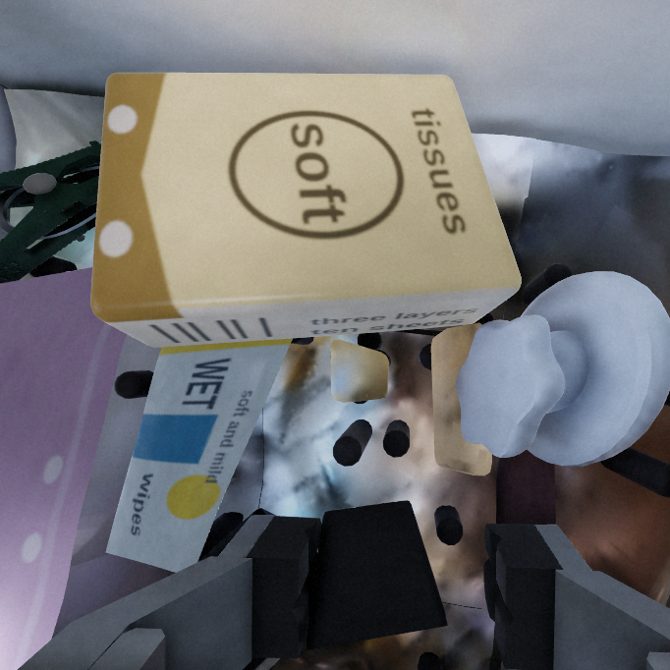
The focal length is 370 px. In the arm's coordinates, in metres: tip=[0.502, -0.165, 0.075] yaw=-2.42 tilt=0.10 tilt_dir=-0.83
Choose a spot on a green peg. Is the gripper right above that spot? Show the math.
Green peg: at (76, 219)
Where the gripper would land: (403, 518)
Offset right in the picture ≈ -0.084 m
Offset up in the picture ≈ 0.076 m
Picture right, in the arm's axes = (cos(yaw), sin(yaw)) = (cos(-2.42), sin(-2.42)) = (-0.751, -0.661)
Picture up, in the arm's axes = (-sin(yaw), cos(yaw)) = (0.661, -0.751)
Move = offset right × picture right + offset up × picture up = -0.084 × (-0.751, -0.661) + 0.076 × (0.661, -0.751) = (0.113, -0.002) m
New position = tip + move = (0.502, -0.165) + (0.113, -0.002) = (0.615, -0.167) m
Distance to move = √(0.113² + (-0.002)²) = 0.113 m
Lined up (within 0.02 m)? 0.113 ≥ 0.02, so no
